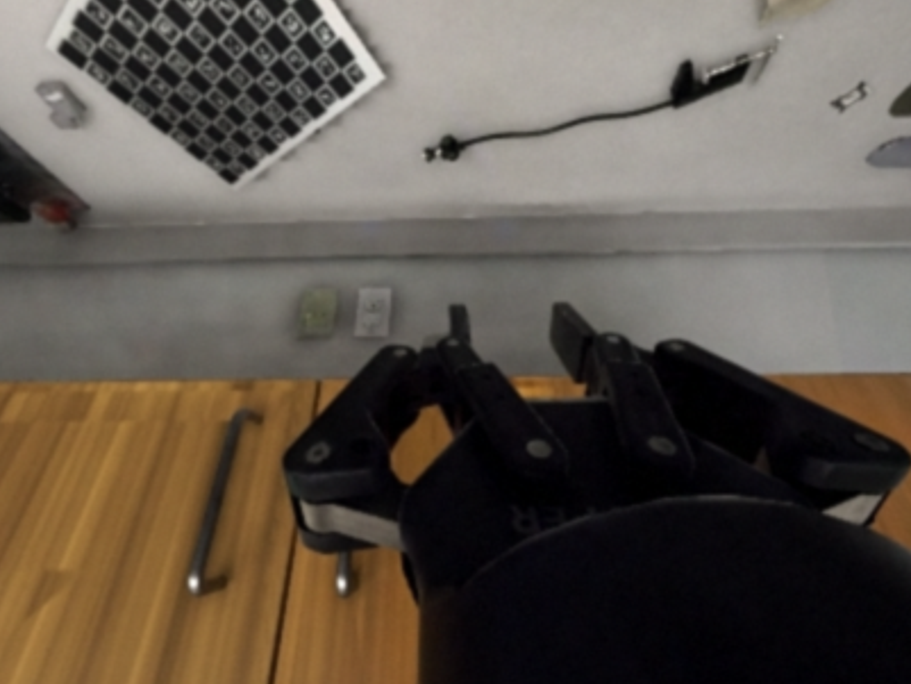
1. How far from the camera would you say point (264,421) is?
27.9cm.
2. How far does point (119,521) sit to either side of the jaws?
Left by 25.0cm.
3. the depth at point (119,521)?
24.9cm.
4. Estimate how far point (264,421) sits to the left or right of the gripper tips.
Left by 16.4cm.
5. Vertical misalignment, gripper frame, to point (264,421): how much and which way?
Down by 11.5cm.
